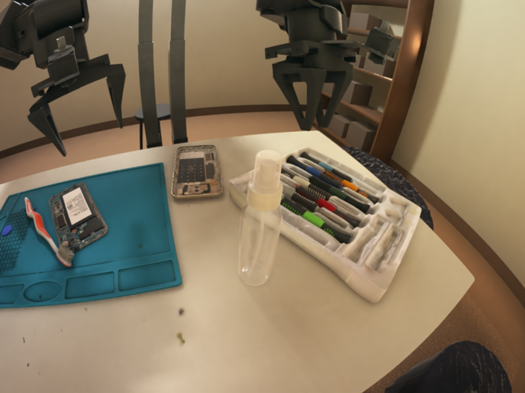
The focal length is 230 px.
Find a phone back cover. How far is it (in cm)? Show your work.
Pixel: (195, 175)
Edges: (173, 173), (219, 169)
Size in pixels = sqrt((219 - 173)^2 + (173 - 169)^2) = 46 px
Real size ≈ 7.2 cm
Distance from the camera = focal length * real size / size in pixels = 230 * 7.2 / 46 = 36.0 cm
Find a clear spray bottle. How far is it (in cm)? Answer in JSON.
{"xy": [262, 208], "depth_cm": 15.5}
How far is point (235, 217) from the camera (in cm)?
28.5
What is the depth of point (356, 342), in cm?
17.1
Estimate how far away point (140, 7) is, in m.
0.432
